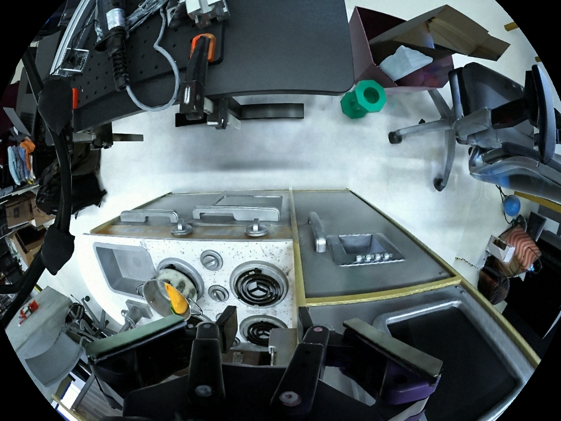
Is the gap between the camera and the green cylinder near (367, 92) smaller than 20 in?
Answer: no
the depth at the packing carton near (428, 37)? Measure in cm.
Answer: Somewhere near 28.2 cm.
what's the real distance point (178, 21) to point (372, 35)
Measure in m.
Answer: It's about 0.945 m.
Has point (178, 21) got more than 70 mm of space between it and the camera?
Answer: yes
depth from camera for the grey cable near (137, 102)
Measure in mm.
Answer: About 183 mm from the camera.
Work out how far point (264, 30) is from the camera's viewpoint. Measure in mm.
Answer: 183 mm, roughly.
